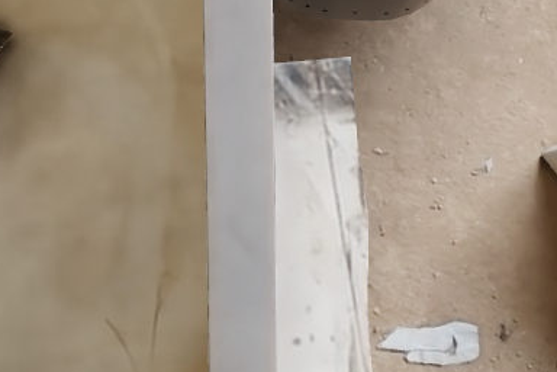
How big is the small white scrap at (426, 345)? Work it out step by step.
Real span ≈ 12.5 cm
Endpoints: (397, 349), (478, 339)
Apparent span = √((478 − 397)² + (349 − 339)²) = 82 px
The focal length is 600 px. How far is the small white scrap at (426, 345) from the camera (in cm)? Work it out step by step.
Distance = focal length × real span / apparent span = 600 × 12.5 / 82 = 91.5 cm
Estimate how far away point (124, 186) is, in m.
0.372
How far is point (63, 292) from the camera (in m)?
0.374
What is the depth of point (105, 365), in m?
0.375
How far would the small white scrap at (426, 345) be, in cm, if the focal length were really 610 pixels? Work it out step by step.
Distance = focal length × real span / apparent span = 610 × 12.5 / 82 = 93.0 cm
